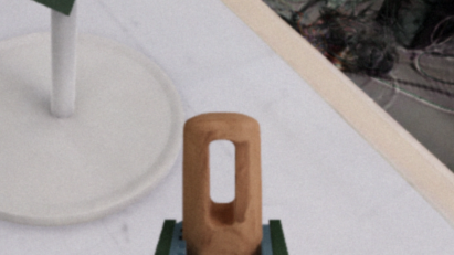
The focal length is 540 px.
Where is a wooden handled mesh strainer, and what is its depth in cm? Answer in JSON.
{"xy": [213, 230], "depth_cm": 14.9}
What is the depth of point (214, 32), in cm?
59.3
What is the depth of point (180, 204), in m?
0.426
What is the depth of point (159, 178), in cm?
42.8
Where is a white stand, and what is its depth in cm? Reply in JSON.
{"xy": [34, 145], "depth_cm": 42.4}
